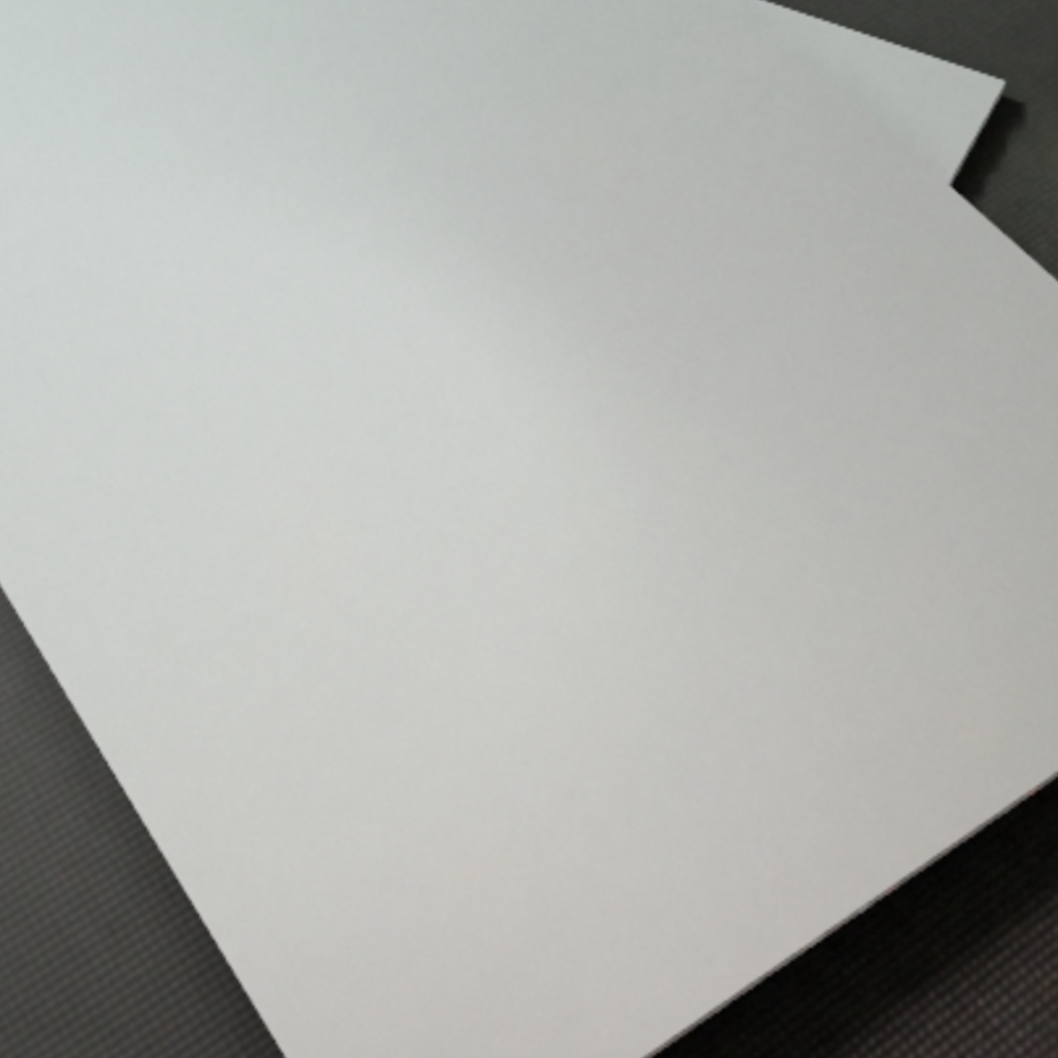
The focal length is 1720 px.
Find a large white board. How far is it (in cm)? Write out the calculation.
Location: (297, 269)
Edges: (34, 639), (883, 126)
Size in the image = √((883 - 34)² + (639 - 126)²) = 992 px
Physical size ≈ 20.0 cm
Distance = focal length · physical size / size in the image = 1720 · 20.0 / 992 = 34.7 cm
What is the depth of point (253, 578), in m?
0.30
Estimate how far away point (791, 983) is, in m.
0.27
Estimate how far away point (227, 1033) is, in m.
0.27
